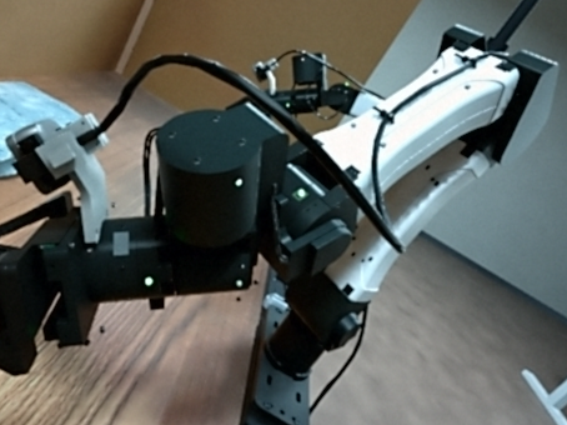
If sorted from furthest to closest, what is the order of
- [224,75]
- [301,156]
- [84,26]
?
[84,26], [301,156], [224,75]

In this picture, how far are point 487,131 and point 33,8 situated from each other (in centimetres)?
95.7

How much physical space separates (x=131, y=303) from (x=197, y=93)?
110.8 centimetres

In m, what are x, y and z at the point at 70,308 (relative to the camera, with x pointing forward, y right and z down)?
(0.227, -0.122, 0.054)

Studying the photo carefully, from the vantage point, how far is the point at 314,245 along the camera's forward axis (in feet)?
0.93

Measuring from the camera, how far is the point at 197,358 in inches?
20.92

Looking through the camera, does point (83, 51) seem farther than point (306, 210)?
Yes

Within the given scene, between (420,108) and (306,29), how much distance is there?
46.96 inches

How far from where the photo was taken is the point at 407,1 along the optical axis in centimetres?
137.2

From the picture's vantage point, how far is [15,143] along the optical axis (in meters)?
0.23

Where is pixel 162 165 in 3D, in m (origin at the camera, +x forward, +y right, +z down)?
(0.209, -0.063, -0.024)

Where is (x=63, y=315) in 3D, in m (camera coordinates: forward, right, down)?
(0.240, -0.134, 0.062)

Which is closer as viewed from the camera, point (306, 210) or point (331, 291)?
point (306, 210)

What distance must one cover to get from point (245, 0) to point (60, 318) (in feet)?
4.55

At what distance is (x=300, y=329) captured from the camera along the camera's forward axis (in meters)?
0.52

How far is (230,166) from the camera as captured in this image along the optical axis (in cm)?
20.5

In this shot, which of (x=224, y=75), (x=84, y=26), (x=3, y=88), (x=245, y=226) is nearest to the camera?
(x=224, y=75)

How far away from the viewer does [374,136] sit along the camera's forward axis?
1.074ft

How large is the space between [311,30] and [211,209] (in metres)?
1.34

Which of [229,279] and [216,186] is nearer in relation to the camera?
[216,186]

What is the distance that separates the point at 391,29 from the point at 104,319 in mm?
1296

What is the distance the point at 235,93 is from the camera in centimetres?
148.6

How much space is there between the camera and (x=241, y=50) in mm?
1436
